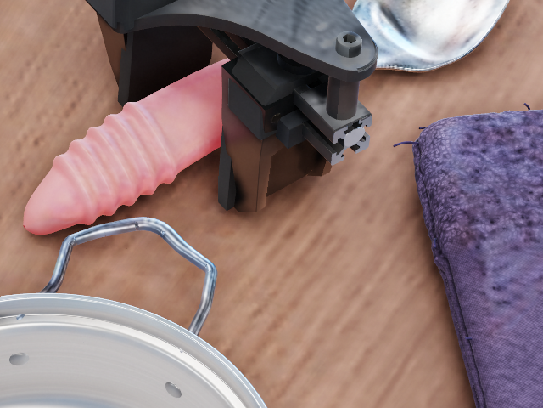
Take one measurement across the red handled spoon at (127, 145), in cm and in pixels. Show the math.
True span ≈ 2.0 cm
Opposite edges: (109, 114), (155, 191)
Span in the image = √((155 − 109)² + (191 − 114)²) = 90 px
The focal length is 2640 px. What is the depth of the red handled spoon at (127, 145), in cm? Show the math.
Depth = focal length × true span ÷ span in the image = 2640 × 2.0 ÷ 90 = 58.7 cm
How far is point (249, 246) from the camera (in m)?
0.589
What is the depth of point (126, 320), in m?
0.538
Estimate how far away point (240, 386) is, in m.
0.526
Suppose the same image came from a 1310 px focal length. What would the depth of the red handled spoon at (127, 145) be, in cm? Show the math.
Depth = focal length × true span ÷ span in the image = 1310 × 2.0 ÷ 90 = 29.1 cm
